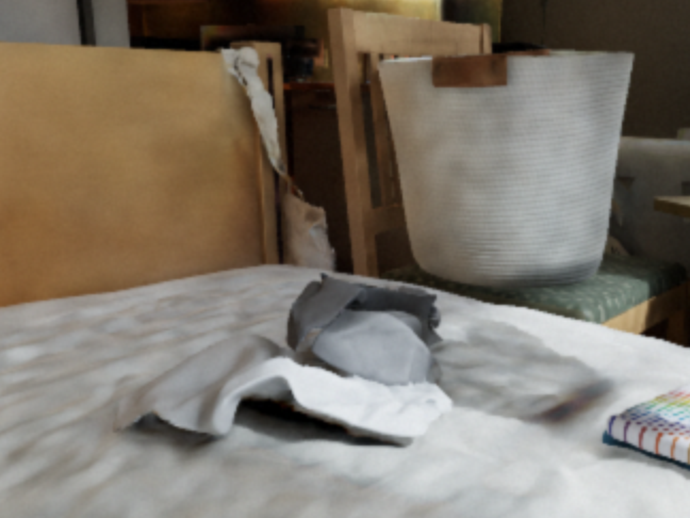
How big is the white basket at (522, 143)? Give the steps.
Real size ≈ 35.6 cm
Opposite edges: (505, 53), (505, 287)
Size in the image = 287 - 53 = 234 px
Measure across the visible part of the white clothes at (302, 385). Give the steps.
Real size ≈ 27.8 cm
Opposite edges: (145, 383), (438, 387)
Size in the image = √((438 - 145)² + (387 - 383)²) = 293 px
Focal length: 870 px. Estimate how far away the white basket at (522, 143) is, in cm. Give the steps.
Depth = focal length × real size / size in the image = 870 × 35.6 / 234 = 132.4 cm
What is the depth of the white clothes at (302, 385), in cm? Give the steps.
Depth = focal length × real size / size in the image = 870 × 27.8 / 293 = 82.5 cm
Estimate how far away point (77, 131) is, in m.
1.23
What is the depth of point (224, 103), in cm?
143.4
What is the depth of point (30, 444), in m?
0.74
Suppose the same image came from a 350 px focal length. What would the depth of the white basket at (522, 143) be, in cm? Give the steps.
Depth = focal length × real size / size in the image = 350 × 35.6 / 234 = 53.2 cm
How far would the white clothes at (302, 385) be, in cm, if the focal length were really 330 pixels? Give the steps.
Depth = focal length × real size / size in the image = 330 × 27.8 / 293 = 31.3 cm
